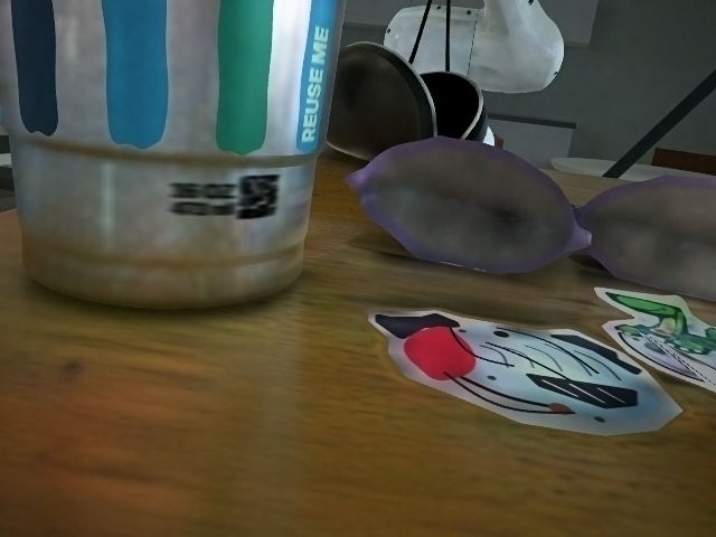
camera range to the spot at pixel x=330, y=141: 18in
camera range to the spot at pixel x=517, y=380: 4in
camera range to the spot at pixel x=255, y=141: 5in
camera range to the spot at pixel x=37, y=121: 4in
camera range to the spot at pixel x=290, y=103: 5in
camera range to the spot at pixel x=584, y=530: 3in
